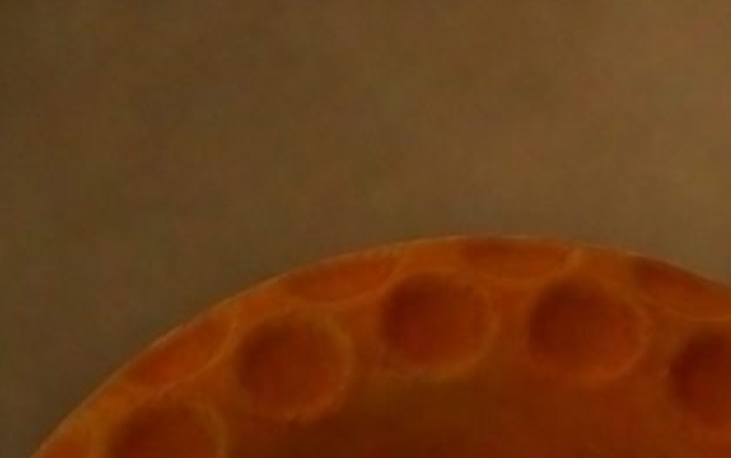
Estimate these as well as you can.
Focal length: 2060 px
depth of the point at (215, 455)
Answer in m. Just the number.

0.157

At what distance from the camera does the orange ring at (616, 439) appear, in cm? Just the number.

15.8

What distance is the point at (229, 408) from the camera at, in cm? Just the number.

15.8

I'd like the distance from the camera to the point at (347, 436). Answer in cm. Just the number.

15.9

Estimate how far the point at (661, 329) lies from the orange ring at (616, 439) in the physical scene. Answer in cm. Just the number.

0.9

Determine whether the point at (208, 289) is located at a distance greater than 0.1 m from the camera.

Yep

